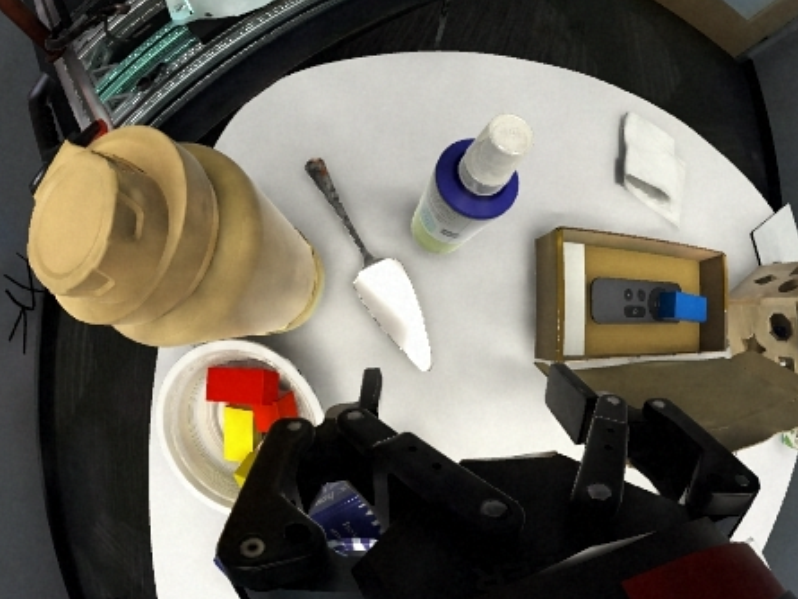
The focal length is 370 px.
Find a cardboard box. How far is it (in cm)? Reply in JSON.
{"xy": [675, 339], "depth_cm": 35.9}
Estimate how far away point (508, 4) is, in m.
1.111
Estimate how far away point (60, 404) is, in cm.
99.9
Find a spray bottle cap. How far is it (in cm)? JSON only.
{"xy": [510, 144], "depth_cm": 14.1}
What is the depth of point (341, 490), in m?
0.302
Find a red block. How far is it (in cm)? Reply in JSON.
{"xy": [264, 390], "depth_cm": 26.9}
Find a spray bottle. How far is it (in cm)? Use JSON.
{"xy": [461, 198], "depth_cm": 19.3}
